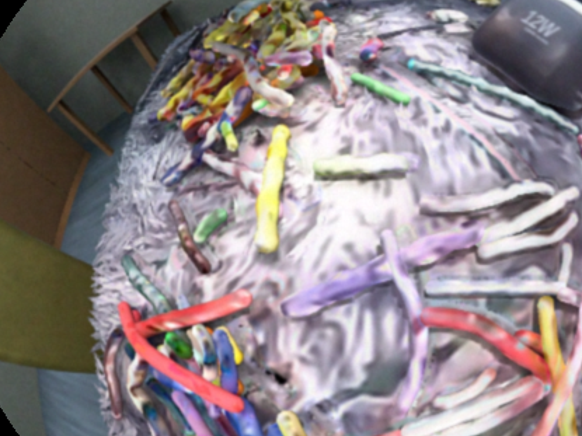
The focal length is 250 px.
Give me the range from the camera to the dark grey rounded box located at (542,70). 6.9 centimeters.
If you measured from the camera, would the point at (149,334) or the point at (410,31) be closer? The point at (149,334).
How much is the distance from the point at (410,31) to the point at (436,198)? 15.8 centimeters.
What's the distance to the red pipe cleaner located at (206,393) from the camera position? 6.4 centimeters.
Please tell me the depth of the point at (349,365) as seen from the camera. 7.0 centimeters.
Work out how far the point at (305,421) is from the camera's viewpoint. 6.5 centimeters.
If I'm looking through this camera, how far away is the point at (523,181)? 6.8 centimeters.
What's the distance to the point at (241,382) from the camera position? 7.7 centimeters.
